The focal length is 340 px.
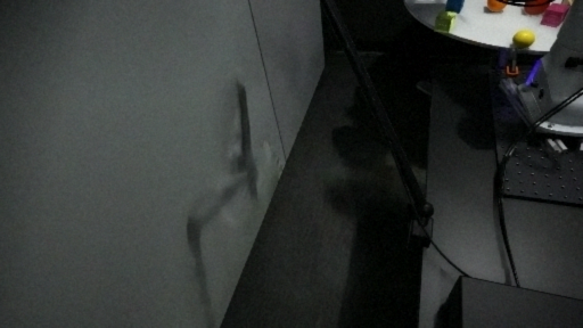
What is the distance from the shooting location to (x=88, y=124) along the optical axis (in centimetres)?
66.5

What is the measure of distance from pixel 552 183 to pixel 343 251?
928 mm

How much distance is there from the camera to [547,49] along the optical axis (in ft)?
3.548

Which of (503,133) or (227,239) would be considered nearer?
(503,133)

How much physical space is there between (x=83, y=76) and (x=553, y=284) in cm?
93.9

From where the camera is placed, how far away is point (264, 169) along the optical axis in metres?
1.604

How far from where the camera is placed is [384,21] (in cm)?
230.6

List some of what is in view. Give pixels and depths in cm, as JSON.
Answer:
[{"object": "yellow green block", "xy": [446, 21], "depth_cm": 119.8}, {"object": "magenta block", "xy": [555, 11], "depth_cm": 112.8}, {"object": "lemon", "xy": [523, 42], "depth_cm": 107.3}]

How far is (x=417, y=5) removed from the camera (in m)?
1.402

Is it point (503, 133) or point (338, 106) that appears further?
point (338, 106)

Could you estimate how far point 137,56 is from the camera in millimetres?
764

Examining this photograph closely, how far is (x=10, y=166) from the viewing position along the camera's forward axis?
54.0 centimetres

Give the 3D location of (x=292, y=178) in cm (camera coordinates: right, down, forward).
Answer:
(0.3, 7.8, 183.6)

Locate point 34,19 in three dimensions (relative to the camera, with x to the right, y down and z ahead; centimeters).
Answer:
(-41.8, -23.4, 54.8)

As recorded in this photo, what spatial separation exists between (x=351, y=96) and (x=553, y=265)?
1761mm

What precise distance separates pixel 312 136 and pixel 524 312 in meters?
1.613

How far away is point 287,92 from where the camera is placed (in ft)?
5.853

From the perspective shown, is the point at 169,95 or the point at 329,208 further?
the point at 329,208
